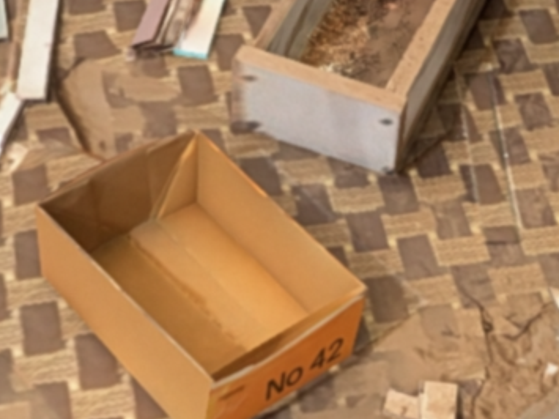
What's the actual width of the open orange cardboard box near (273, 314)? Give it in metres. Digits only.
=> 0.23
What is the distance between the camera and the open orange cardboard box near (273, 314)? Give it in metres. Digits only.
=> 1.29
